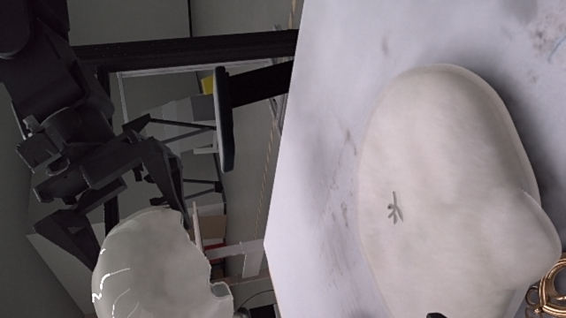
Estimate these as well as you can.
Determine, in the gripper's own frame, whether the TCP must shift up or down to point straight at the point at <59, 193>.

Move the gripper down.

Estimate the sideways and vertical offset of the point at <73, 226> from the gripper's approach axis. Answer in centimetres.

It's 19.5 cm left and 13.9 cm down.

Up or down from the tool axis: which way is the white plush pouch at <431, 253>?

You'd move down.

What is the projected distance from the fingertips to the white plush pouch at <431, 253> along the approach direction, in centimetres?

The white plush pouch at <431, 253>: 8.3 cm.

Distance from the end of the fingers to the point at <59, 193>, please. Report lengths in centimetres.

About 38.7 cm from the point at <59, 193>.

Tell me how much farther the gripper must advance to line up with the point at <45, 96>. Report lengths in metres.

Around 0.326 m to go.

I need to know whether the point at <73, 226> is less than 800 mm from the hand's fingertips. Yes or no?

Yes

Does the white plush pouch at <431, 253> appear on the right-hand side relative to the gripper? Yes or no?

Yes

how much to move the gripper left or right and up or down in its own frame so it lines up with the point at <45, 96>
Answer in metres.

Move 0.220 m left and 0.027 m down.

